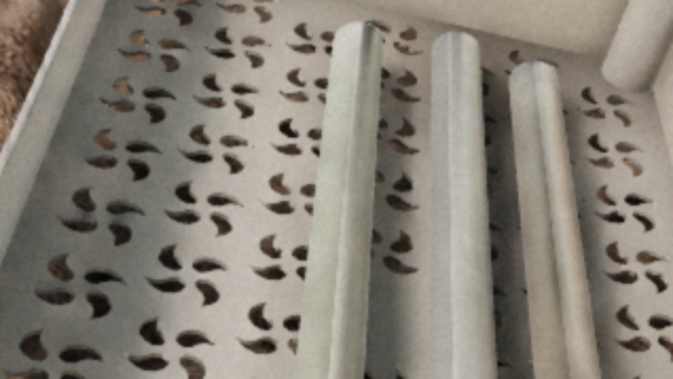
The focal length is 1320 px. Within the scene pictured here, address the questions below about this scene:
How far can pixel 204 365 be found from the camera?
1.000ft

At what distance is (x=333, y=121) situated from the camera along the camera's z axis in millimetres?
370

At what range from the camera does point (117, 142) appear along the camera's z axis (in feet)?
1.19

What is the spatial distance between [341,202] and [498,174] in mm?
76

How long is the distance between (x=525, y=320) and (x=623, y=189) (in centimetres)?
7.7

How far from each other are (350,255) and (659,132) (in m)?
0.16

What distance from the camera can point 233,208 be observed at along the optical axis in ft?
1.16

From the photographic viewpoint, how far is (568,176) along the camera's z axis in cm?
37.3

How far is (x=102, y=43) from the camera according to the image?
40.0 cm

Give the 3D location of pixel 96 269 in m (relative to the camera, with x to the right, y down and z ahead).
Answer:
(-0.058, 0.019, 0.321)

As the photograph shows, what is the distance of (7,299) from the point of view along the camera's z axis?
30.3 centimetres

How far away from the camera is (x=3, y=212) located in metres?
0.29

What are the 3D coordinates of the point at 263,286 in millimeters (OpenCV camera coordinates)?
(-18, 24, 332)

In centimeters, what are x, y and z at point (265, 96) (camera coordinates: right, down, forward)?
(-2.1, -2.8, 40.0)

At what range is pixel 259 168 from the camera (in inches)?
14.62

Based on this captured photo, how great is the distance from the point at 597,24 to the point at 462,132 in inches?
4.16
